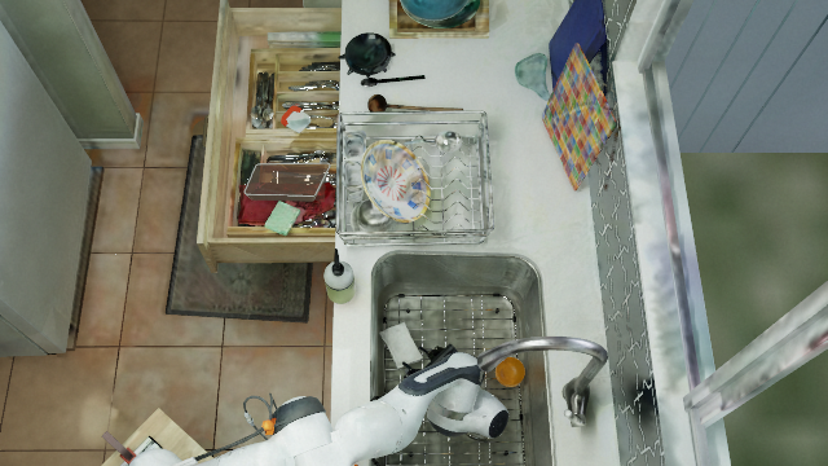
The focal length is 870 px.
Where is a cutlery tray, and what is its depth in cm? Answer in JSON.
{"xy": [278, 65], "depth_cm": 259.0}
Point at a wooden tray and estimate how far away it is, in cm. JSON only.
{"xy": [404, 23], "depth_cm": 242.3}
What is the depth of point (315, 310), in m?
3.063
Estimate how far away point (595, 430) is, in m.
1.984
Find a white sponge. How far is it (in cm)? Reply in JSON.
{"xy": [403, 346], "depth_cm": 226.6}
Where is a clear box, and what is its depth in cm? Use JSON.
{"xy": [289, 176], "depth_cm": 233.7}
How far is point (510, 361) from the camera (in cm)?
226.3
